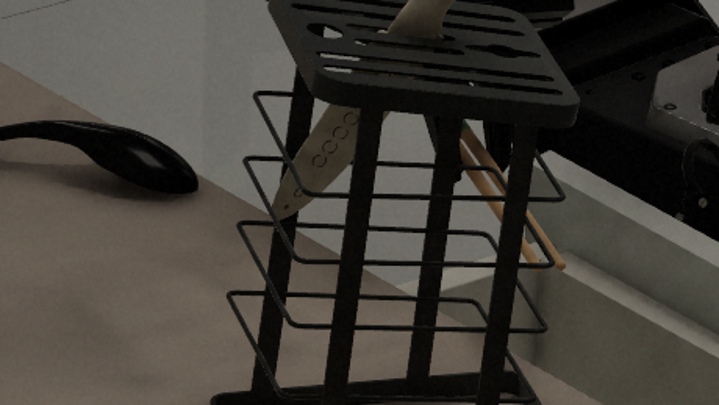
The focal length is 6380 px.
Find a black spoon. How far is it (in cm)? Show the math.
Location: (144, 166)
Endpoints: (28, 122), (198, 178)
Span in the image = √((198 - 28)² + (178 - 122)²) = 179 px
True span ≈ 9.1 cm
Depth = focal length · true span / span in the image = 6380 · 9.1 / 179 = 324.3 cm
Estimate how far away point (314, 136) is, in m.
2.886
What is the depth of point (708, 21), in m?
3.585
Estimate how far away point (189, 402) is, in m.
2.999
